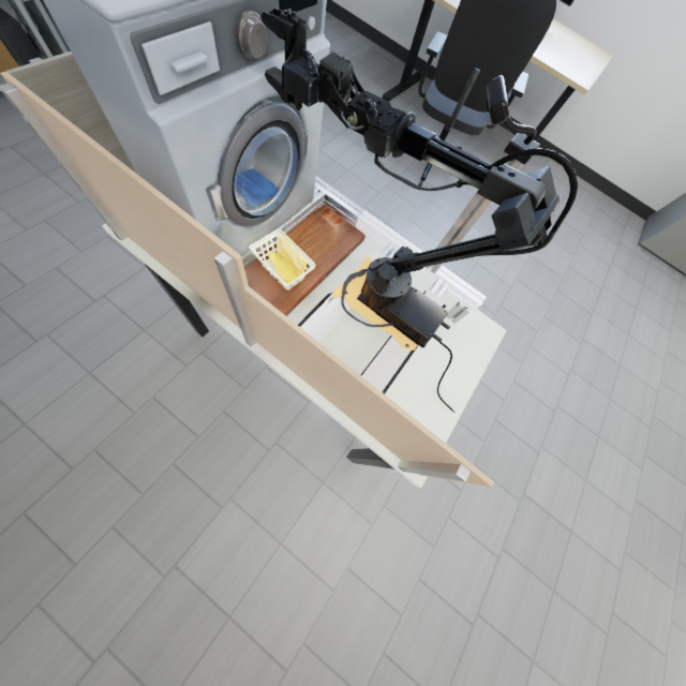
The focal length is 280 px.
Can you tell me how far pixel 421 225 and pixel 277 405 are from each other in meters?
1.672

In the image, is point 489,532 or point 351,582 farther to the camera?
point 489,532

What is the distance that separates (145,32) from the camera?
1.039 ft

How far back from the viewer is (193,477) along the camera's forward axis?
50.95 inches

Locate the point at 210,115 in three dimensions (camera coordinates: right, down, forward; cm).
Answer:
(-19.8, -34.1, 42.2)

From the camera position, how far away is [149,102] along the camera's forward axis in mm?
364

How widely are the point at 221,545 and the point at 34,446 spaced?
92.2 centimetres

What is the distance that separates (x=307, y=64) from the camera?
1.243 ft

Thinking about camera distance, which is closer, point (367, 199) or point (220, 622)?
point (220, 622)

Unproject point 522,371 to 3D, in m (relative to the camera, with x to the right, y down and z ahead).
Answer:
(1.160, 0.184, 1.822)

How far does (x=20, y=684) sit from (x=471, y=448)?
202.4 cm

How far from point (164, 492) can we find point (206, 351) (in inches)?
26.60

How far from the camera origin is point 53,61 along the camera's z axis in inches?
20.32

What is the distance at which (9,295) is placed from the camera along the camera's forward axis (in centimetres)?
143.5

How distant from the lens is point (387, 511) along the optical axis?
4.547 ft

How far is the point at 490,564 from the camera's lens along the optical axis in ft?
4.537

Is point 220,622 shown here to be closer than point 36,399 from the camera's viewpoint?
Yes
